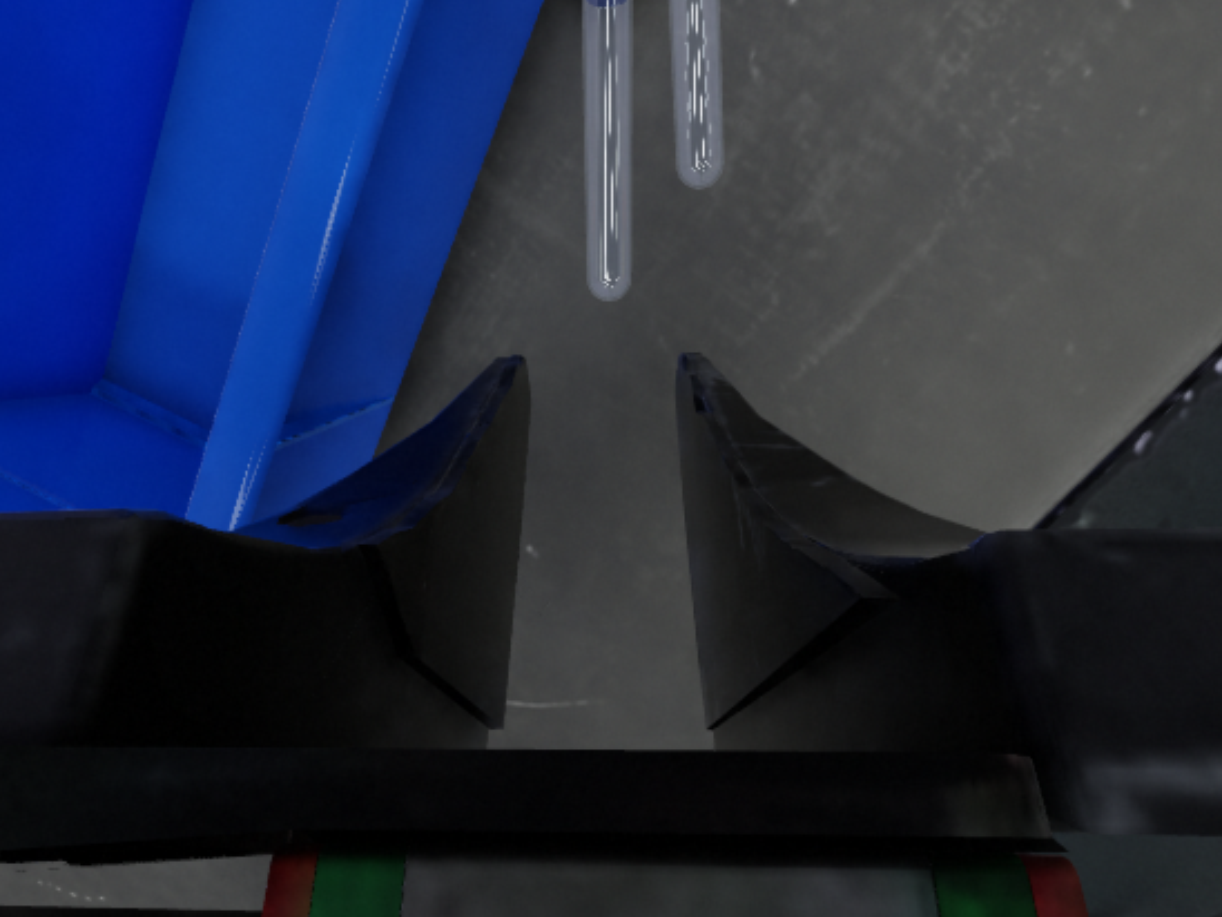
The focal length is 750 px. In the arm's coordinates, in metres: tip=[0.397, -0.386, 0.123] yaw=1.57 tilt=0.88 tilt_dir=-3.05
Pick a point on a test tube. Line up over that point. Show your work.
Test tube: at (600, 7)
Spot straight below the gripper: (630, 329)
Error right in the picture ≈ -0.006 m
Error up in the picture ≈ 0.073 m
Picture right, in the arm's axes = (cos(yaw), sin(yaw)) = (cos(1.57), sin(1.57)) = (0.001, 1.000)
Picture up, in the arm's axes = (-sin(yaw), cos(yaw)) = (-1.000, 0.001)
Move = error right × picture right + error up × picture up = -0.006 × (0.001, 1.000) + 0.073 × (-1.000, 0.001) = (-0.073, -0.006) m
New position = tip + move = (0.397, -0.386) + (-0.073, -0.006) = (0.324, -0.392) m
Length of the move = √((-0.073)² + (-0.006)²) = 0.073 m
Lined up to begin with (within 0.02 m)? 0.073 ≥ 0.02, so no
